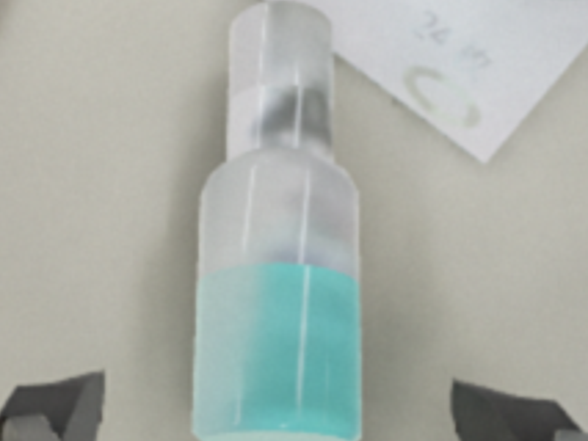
Query: What depth would a depth sensor at the camera report for the small bottle at column 291, row 398?
Result: Around 0.213 m.
Query: what is distance of point column 465, row 299 to the camera
Result: It's about 0.262 m away.
Query: Who is nearer to the camera, point column 274, row 219 or point column 559, row 282?
Result: It looks like point column 274, row 219 is nearer.
Query: Depth estimate for point column 379, row 323, please.
Result: About 0.258 m.
Query: How do point column 316, row 288 and point column 523, row 158 compare, which is closer to the camera?
Result: Going with point column 316, row 288.
Query: How far off is the small bottle at column 291, row 398 from point column 465, row 299?
Result: 0.066 m or so.
